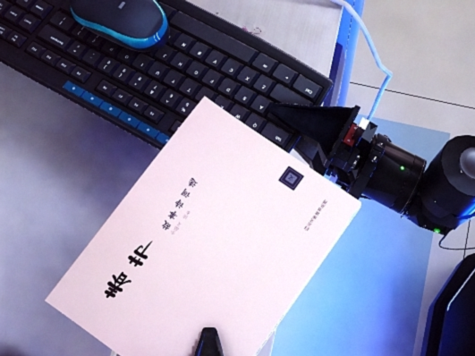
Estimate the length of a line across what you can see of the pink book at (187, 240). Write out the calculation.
True span ≈ 16.3 cm
Edge pixels: (125, 195), (286, 312)
Span in pixels = √((286 - 125)² + (312 - 195)²) = 199 px
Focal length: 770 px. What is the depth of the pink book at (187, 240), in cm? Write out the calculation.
Depth = focal length × true span / span in pixels = 770 × 16.3 / 199 = 63.1 cm
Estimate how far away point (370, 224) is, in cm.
169.1
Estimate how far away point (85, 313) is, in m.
0.609
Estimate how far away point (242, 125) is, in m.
0.650
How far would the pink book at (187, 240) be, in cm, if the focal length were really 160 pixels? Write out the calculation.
Depth = focal length × true span / span in pixels = 160 × 16.3 / 199 = 13.1 cm
